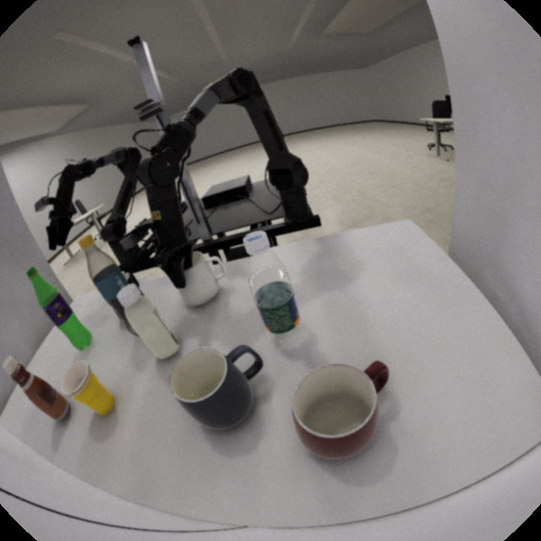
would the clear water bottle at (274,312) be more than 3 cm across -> yes
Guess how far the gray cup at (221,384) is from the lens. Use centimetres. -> 24.4 cm
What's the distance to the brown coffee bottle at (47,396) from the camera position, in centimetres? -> 28.4 cm
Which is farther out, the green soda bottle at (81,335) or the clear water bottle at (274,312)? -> the green soda bottle
